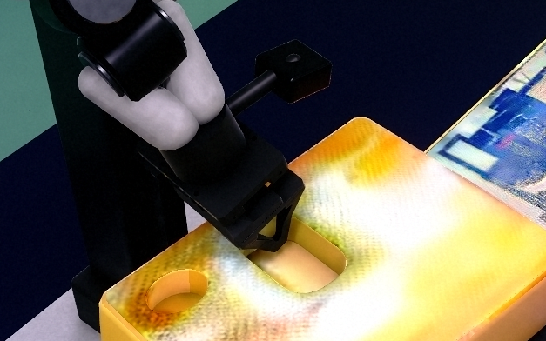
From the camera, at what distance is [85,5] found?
2.059ft

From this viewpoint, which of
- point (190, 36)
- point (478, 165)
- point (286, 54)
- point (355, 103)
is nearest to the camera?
point (190, 36)

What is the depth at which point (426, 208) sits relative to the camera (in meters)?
0.824

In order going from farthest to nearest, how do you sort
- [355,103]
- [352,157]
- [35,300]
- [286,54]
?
1. [355,103]
2. [35,300]
3. [352,157]
4. [286,54]

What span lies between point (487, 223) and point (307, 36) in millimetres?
1577

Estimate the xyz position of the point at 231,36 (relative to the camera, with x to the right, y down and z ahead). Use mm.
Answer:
(-92, -296, 2357)

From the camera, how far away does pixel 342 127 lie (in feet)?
2.966

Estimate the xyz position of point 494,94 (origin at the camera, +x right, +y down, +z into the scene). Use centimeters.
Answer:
(21.2, -7.3, 102.7)

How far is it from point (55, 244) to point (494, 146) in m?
1.123

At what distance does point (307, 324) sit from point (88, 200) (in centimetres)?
68.4

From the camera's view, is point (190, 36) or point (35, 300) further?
point (35, 300)

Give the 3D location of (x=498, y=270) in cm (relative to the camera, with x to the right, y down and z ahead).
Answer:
(16.2, 7.2, 77.0)

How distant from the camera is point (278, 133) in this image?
2114 millimetres

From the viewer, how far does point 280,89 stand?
0.767 meters

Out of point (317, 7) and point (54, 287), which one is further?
point (317, 7)

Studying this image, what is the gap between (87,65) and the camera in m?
0.695

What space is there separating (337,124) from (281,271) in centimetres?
132.6

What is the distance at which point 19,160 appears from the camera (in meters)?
2.081

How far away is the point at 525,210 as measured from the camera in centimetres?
91.3

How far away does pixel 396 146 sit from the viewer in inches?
34.68

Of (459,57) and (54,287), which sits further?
(459,57)

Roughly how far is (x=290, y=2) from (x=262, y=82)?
1.716 meters

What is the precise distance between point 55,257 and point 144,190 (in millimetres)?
604
